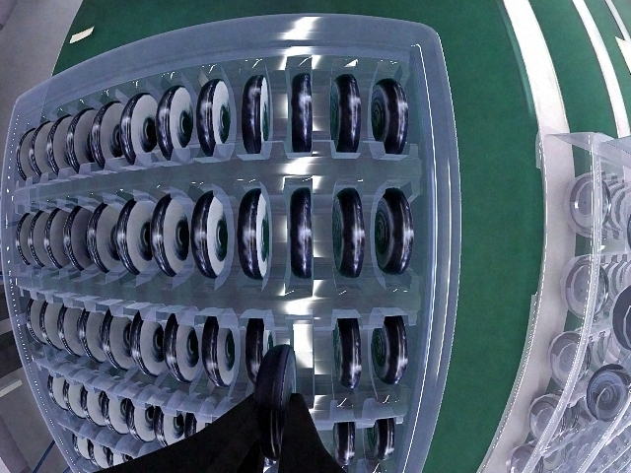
Between the surface at (526, 11) and the black component at (299, 101), the nearer to the camera turns out to be the black component at (299, 101).
The distance from the camera to the surface at (459, 467) is 151 mm.
The depth of the surface at (470, 449) is 150 mm.
The camera sees the surface at (450, 382) at a depth of 146 mm.
The 3D distance between the surface at (49, 139) and the black component at (299, 101) comes to 136 mm.
The distance between the camera and the surface at (49, 139) comes out to 92 mm.
Behind the surface at (344, 432), at a greater camera distance, sits the surface at (547, 85), by 28 mm.
A string stretched from the surface at (459, 467) to the surface at (526, 11) would measure 399 mm.
